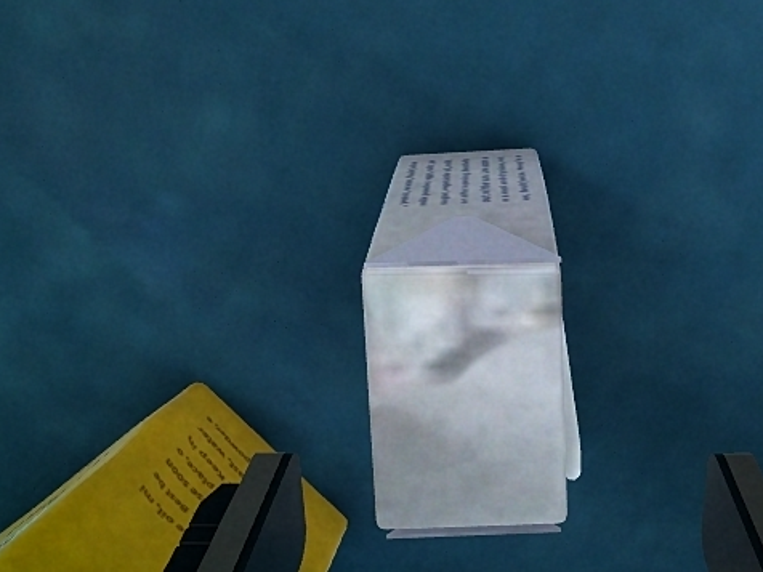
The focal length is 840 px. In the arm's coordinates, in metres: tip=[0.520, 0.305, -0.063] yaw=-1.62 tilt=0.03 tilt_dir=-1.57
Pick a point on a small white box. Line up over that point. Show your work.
Small white box: pixel (502, 420)
Spot straight below the gripper: (499, 410)
Error right in the image: about 0.000 m
Error up in the image: about -0.002 m
Image right, in the arm's axes = (cos(yaw), sin(yaw)) = (cos(-1.62), sin(-1.62)) = (-0.049, -0.999)
Image up, in the arm's axes = (-sin(yaw), cos(yaw)) = (0.999, -0.049)
Move = error right * image right + error up * image up = 0.000 * (-0.049, -0.999) + (-0.002) * (0.999, -0.049) = (-0.002, 0.000) m
Goal = tip + move = (0.520, 0.305) + (-0.002, 0.000) = (0.518, 0.305) m
Distance to move = sqrt((-0.002)^2 + 0.000^2) = 0.002 m
Lined up to begin with (within 0.02 m)? 0.002 < 0.02, so yes
